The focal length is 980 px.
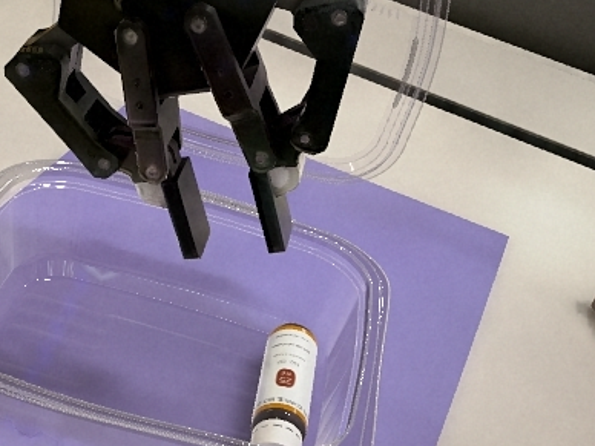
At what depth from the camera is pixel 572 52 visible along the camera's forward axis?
88.5 centimetres

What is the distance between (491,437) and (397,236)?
0.499 ft

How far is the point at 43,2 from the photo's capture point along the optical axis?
74.4 cm

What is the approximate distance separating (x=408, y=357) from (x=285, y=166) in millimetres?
173

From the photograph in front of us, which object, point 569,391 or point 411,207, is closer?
point 569,391

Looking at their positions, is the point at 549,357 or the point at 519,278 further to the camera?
the point at 519,278

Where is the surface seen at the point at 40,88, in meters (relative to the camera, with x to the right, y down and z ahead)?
(-0.096, -0.051, 0.362)

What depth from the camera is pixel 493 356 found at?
530 millimetres

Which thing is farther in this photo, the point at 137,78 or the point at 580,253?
the point at 580,253

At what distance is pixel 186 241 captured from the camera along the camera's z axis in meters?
0.395

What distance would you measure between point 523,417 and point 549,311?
9.5cm

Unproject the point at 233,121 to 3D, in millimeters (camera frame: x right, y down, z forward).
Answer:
(-23, -37, 359)

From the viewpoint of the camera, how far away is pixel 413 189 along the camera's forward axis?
64.9 cm

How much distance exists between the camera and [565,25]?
0.877 meters

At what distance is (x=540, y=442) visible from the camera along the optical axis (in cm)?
48.6

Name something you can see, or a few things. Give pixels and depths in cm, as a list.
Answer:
- small white bottle (278, 399): 42.4 cm

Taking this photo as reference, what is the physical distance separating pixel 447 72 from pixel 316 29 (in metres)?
0.486

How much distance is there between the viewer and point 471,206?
25.54 inches
